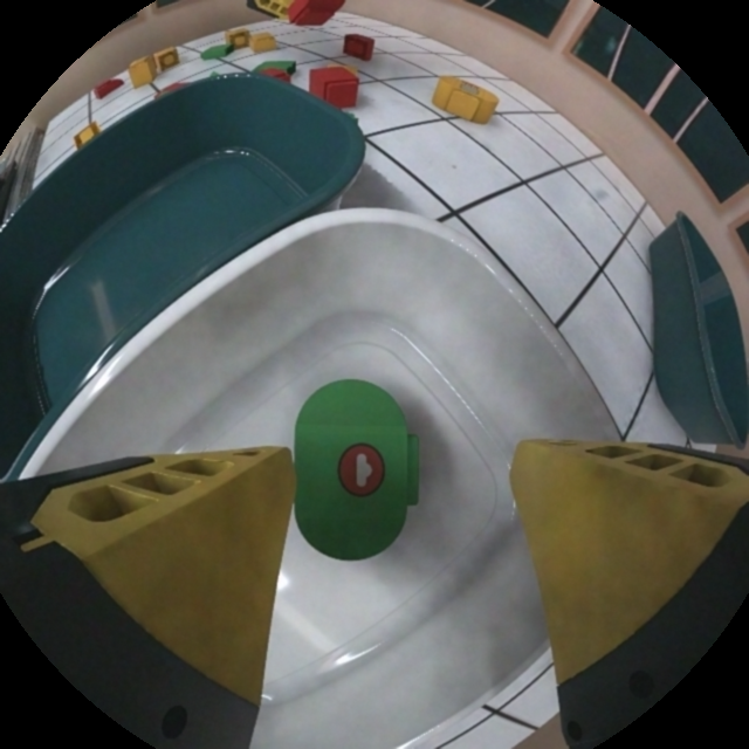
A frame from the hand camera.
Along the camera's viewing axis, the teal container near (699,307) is 0.124 m out.
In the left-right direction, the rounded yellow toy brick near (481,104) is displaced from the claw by 0.095 m right.
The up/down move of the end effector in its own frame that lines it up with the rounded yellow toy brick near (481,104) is 0.231 m up.
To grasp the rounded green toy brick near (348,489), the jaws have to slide left.
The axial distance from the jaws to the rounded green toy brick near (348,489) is 0.013 m.
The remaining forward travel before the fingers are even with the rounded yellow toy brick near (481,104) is 0.199 m.
